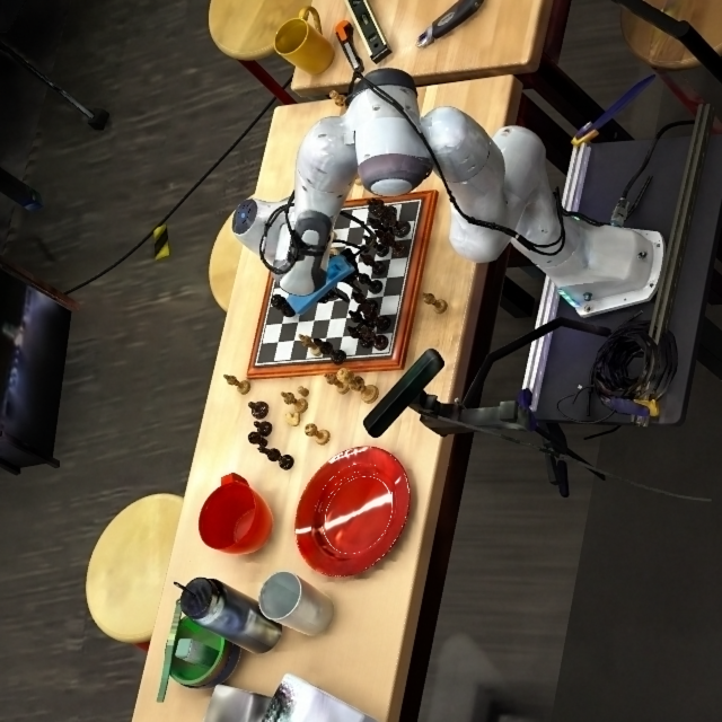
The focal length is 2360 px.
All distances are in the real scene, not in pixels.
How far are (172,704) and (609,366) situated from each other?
1.051m

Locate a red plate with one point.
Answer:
[354,489]

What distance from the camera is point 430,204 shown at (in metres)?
4.574

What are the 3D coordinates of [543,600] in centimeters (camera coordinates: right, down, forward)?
(40.9, 53.8, 529.3)

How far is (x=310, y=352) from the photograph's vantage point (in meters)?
4.594

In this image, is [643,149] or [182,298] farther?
[182,298]

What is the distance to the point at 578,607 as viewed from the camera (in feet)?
17.158

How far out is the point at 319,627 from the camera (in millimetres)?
4313

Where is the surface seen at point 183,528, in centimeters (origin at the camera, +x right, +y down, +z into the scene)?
(-34.9, 32.9, 463.2)

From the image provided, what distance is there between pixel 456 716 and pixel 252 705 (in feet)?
3.564

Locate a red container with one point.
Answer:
(236, 521)

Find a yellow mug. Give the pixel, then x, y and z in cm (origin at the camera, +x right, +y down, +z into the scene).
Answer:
[302, 49], at (-11.9, -64.0, 483.6)

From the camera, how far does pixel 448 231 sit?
4539 mm

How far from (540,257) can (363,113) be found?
0.531m

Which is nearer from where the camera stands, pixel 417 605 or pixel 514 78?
pixel 417 605

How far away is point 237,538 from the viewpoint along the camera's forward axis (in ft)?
14.893

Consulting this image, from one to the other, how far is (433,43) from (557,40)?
252 mm

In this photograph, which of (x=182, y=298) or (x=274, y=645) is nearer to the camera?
(x=274, y=645)

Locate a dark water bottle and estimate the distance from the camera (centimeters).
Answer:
(244,630), 430.6 centimeters

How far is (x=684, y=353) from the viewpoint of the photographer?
13.861ft

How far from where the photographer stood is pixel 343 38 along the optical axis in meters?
4.895
